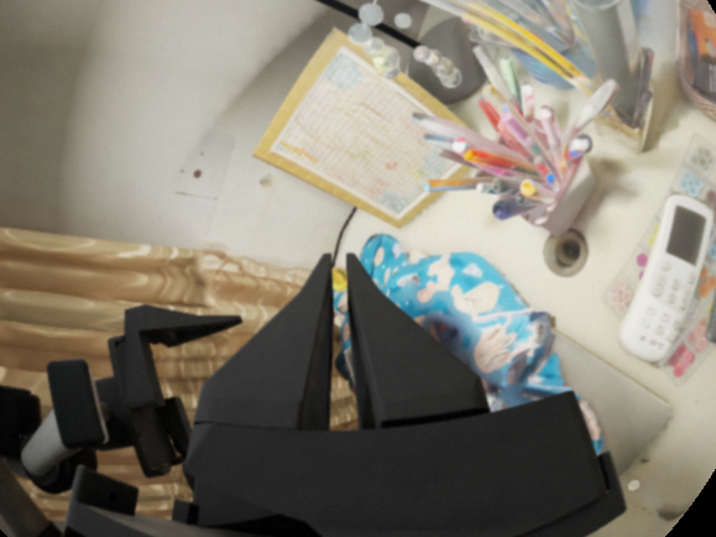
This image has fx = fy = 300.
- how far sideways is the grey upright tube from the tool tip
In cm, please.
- 16.7 cm right.
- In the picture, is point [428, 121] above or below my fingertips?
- Above.
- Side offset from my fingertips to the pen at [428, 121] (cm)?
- 7.4 cm right.
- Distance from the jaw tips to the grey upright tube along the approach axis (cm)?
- 6.6 cm.
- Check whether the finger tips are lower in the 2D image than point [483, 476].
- No.
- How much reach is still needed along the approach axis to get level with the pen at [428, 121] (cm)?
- 14.7 cm.
